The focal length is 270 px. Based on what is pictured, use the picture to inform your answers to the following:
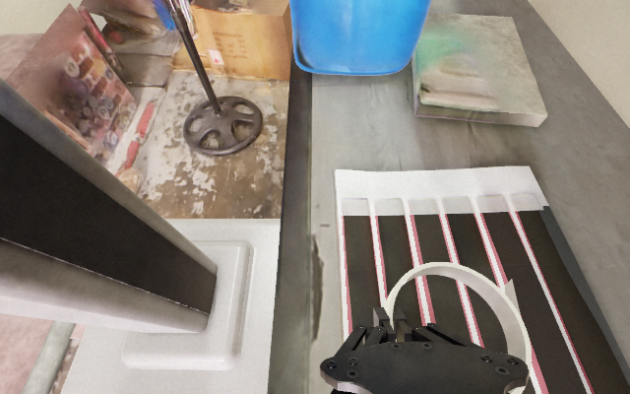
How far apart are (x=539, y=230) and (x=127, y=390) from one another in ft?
2.785

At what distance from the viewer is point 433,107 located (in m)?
0.334

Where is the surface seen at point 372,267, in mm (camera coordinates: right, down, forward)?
(53, 64, 249)

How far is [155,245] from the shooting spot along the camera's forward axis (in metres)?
0.445

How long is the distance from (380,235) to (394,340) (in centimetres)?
12.0

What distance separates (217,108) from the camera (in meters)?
1.361

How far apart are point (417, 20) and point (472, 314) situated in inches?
12.38

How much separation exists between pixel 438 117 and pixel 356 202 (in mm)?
169

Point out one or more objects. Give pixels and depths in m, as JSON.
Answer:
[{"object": "white sheet", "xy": [364, 192], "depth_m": 0.291}, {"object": "cream masking tape roll", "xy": [509, 321], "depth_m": 0.177}, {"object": "stand fan", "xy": [217, 119], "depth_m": 1.403}, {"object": "flat square slab", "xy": [459, 46], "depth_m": 0.392}]

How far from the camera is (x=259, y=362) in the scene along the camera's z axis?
64.7 cm

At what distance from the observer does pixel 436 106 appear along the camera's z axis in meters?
0.333

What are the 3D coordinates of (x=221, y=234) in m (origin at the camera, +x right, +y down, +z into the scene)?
(-0.278, 0.113, 0.814)

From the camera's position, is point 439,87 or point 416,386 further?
point 439,87

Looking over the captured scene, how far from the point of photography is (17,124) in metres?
0.248

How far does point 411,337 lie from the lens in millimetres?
158

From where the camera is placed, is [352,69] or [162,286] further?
[162,286]

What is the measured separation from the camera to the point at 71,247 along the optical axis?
296mm

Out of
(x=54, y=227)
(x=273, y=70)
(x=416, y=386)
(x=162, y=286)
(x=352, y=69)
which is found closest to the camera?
(x=416, y=386)
